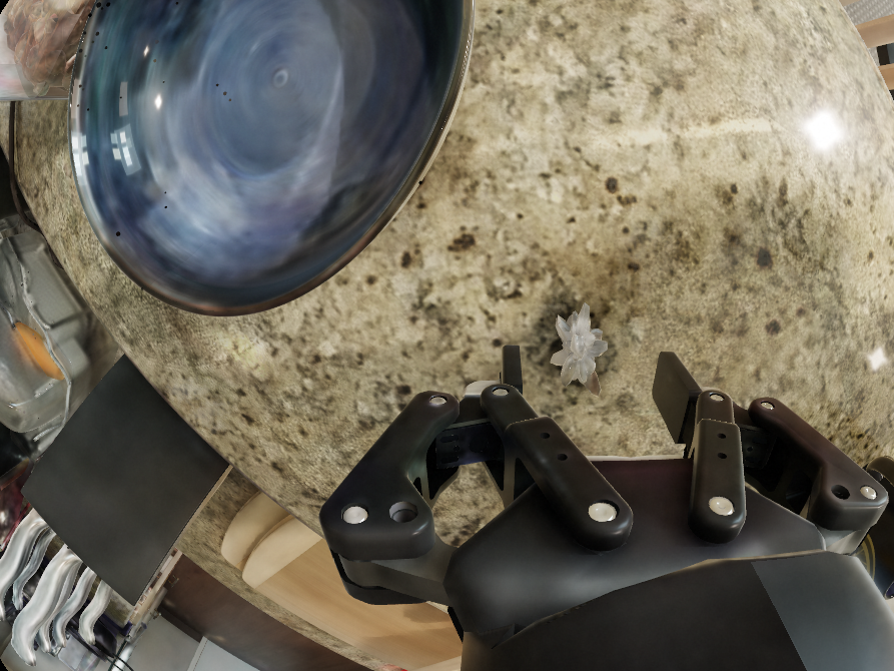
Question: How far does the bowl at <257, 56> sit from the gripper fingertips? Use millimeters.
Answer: approx. 210 mm

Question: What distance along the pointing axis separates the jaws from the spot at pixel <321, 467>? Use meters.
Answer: approx. 0.029 m

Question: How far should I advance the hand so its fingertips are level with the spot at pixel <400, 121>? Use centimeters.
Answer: approx. 1.5 cm

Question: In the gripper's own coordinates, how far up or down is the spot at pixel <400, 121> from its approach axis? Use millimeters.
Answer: up 101 mm

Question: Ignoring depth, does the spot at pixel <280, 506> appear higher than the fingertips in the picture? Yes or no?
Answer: no

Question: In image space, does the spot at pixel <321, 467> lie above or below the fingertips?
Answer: below

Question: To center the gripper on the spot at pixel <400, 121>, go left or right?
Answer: left

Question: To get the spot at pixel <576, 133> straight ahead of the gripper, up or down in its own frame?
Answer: up

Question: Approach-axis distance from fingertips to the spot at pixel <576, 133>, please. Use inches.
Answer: approx. 1.3 in

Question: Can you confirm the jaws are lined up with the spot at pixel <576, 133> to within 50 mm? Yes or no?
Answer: no

